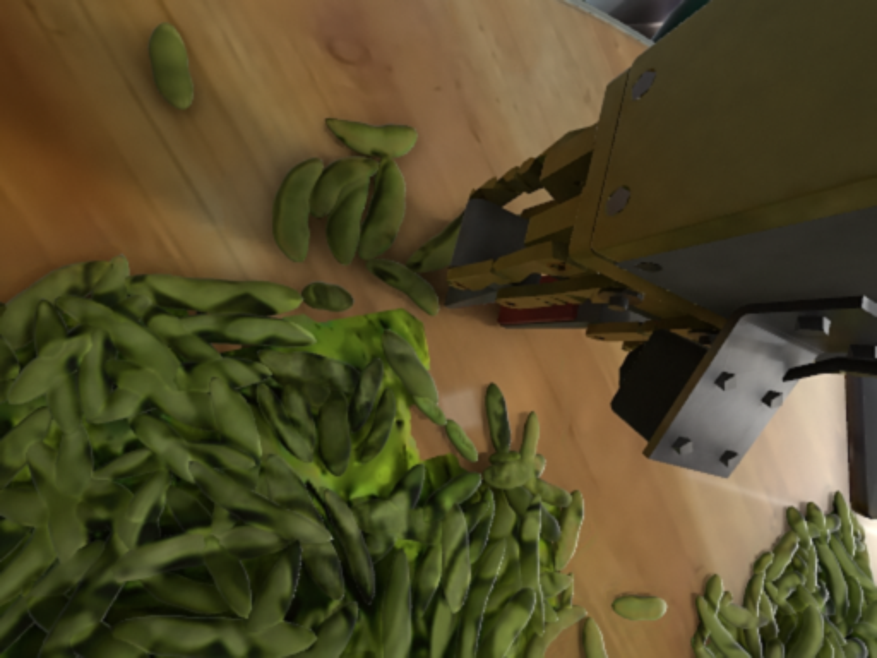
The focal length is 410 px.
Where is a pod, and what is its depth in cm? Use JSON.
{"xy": [285, 484], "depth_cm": 14.5}
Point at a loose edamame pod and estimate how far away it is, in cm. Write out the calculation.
Position in the image: (302, 175)
Edges: (284, 255), (302, 161)
Size in pixels = sqrt((302 - 284)^2 + (255 - 161)^2) = 96 px
Real size: about 4.1 cm
Depth = focal length * real size / size in pixels = 410 * 4.1 / 96 = 17.5 cm
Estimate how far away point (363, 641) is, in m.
0.154
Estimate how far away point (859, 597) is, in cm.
30.6
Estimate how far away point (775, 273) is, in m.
0.063
